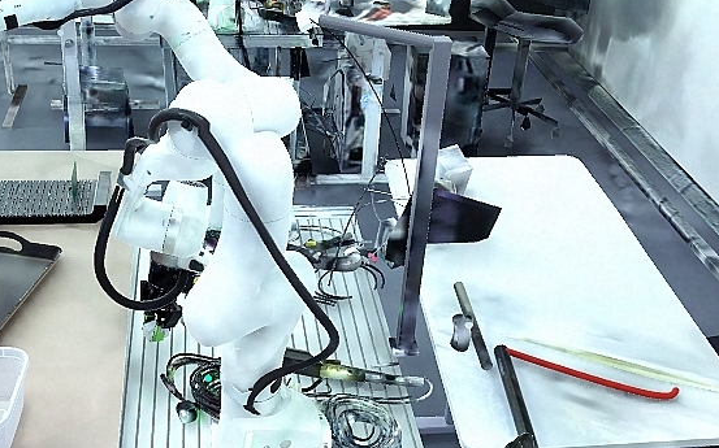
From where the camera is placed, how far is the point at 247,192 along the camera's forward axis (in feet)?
4.753

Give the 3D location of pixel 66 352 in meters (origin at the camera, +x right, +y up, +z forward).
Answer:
(-0.568, -0.250, 1.810)

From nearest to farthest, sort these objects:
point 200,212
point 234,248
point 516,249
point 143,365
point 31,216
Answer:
point 234,248
point 200,212
point 143,365
point 31,216
point 516,249

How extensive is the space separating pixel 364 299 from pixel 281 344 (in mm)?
639

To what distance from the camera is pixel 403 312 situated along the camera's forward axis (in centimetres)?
203.3

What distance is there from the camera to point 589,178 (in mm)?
2740

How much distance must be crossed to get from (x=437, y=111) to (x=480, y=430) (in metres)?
0.610

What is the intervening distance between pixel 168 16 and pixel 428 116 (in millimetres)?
793

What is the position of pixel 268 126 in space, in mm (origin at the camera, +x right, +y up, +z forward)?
(-145, 155, 1487)

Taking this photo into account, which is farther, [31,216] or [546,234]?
[546,234]

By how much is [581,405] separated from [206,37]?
1.223m

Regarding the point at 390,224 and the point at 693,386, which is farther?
the point at 390,224

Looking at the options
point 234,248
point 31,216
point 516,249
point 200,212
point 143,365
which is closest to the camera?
point 234,248

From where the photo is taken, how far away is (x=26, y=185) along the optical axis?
231.9 cm

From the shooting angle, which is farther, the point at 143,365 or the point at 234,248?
the point at 143,365

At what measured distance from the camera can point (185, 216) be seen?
1.782 m

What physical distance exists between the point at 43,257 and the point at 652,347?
134.6cm

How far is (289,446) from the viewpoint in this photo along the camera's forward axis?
1.788 m

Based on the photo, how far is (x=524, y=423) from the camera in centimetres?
173.2

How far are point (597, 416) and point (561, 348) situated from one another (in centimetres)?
21.3

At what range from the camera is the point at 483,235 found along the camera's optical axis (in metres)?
2.374

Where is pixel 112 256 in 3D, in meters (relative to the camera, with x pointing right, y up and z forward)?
(-0.561, -0.074, 2.117)

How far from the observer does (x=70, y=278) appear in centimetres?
202.9
